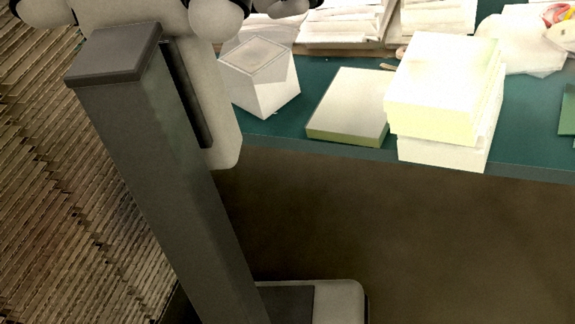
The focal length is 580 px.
is the point at <34, 84> closer than 90 cm to the camera

No

Now find how far the flat square slab located at <360, 90> is from the point at <43, 206>. Report lengths in cm.

74 cm

In this image, is the flat square slab located at <360, 90> over 300 cm away from the camera?

No

If I'm looking through this camera, how far away is the white rectangular block located at <475, 159>? Report lengths in cm.

112 cm

